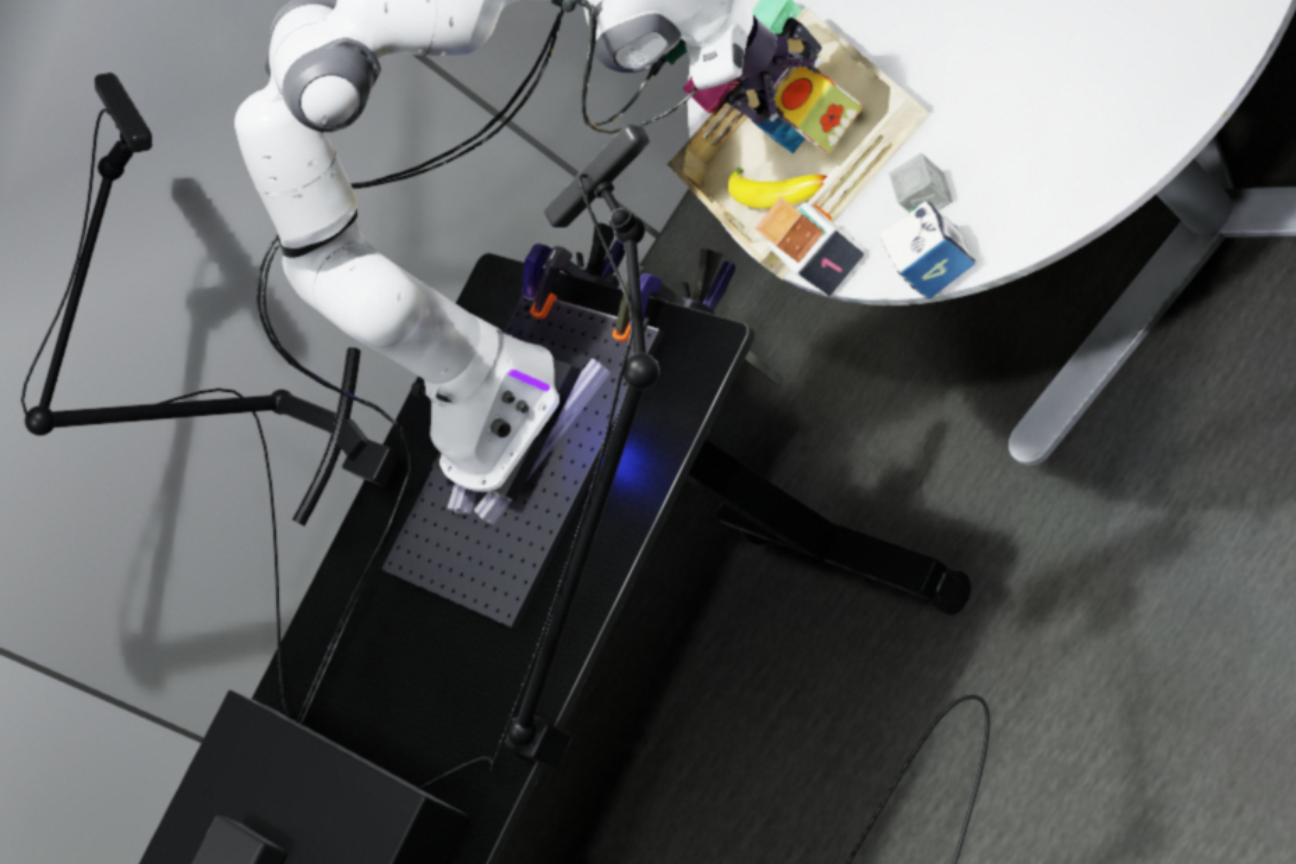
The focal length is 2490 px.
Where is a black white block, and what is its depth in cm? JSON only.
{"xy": [826, 256], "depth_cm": 326.7}
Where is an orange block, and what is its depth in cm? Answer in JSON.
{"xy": [801, 233], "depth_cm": 324.3}
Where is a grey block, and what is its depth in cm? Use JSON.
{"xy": [924, 176], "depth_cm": 323.3}
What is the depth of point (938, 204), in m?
3.258
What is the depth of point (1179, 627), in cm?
364.4
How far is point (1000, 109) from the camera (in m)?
3.275
